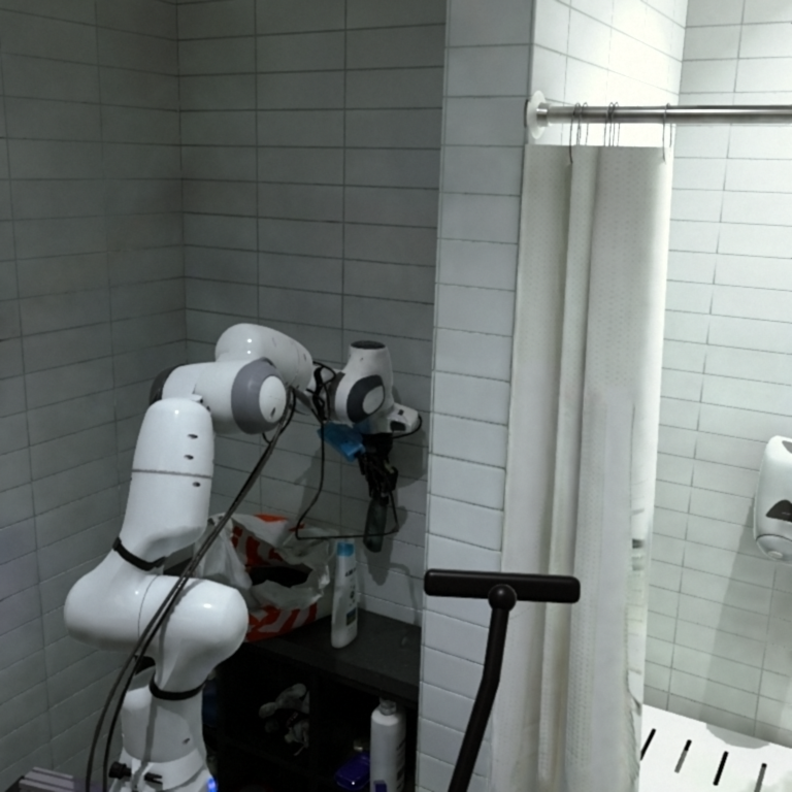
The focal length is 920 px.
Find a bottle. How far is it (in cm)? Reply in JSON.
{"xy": [373, 516], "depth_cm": 191.4}
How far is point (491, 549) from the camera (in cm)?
158.3
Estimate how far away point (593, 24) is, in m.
1.594
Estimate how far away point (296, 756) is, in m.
2.015
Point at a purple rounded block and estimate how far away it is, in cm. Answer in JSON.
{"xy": [358, 776], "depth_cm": 192.4}
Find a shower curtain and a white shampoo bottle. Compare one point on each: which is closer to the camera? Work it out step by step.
Shower curtain: pixel (578, 720), depth ≈ 151.3 cm
White shampoo bottle: pixel (343, 563), depth ≈ 186.2 cm
Comparison: 151.3 < 186.2
Closer: shower curtain
